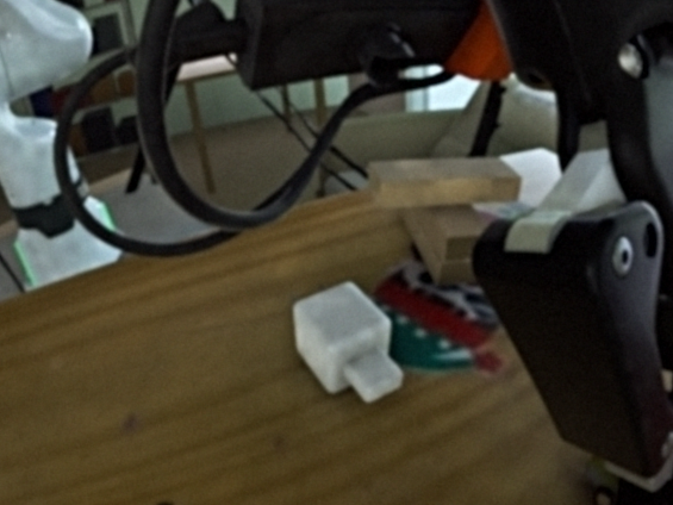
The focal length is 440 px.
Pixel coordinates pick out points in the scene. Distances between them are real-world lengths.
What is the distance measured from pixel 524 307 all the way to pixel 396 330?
0.385 feet

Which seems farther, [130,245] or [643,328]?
[130,245]

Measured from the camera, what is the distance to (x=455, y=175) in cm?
20.7

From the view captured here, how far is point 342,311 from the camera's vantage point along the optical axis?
153mm

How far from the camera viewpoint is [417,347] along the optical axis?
17.5 cm

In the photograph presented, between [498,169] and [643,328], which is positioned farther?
[498,169]

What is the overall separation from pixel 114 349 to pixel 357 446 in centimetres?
11.3

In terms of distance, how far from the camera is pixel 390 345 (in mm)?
175

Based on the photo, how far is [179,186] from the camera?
0.088 m

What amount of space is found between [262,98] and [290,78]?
174 millimetres

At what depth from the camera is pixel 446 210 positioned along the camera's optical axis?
208mm

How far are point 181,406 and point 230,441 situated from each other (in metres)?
0.025

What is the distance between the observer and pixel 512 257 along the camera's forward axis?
6.5cm

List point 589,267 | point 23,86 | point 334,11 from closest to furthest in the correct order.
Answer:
point 589,267, point 334,11, point 23,86

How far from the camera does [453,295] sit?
201 millimetres

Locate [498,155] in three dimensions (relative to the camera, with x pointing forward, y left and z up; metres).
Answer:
(1.567, -0.610, 0.368)

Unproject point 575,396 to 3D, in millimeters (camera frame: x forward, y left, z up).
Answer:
(71, -45, -25)
